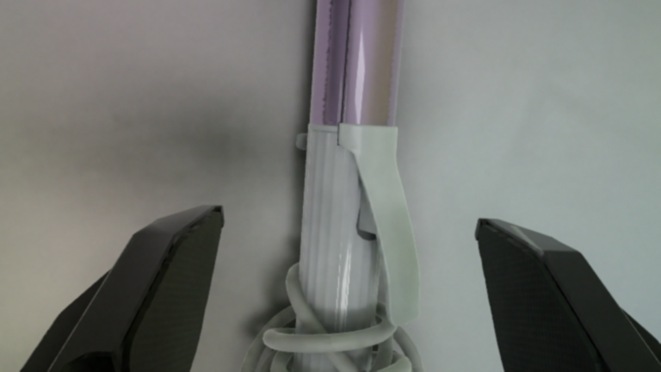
Measured left/right from the fingertips, the surface at (x=113, y=90) sits 8.3 centimeters to the left.
The Euclidean distance from the gripper fingertips to the surface at (x=32, y=161) is 12.1 centimeters.
The left-right offset of the surface at (x=462, y=99) with respect to the end effector is 4.6 centimeters to the right.
Only counting the approach direction, the surface at (x=462, y=99) is forward of the fingertip plane by 8.7 centimeters.
Ignoring sideways offset, the surface at (x=113, y=90) is ahead of the fingertips along the gripper's axis by 6.2 centimeters.
In the end effector frame, the vertical misalignment between the approach axis and the surface at (x=113, y=90) is 1.2 centimeters up.
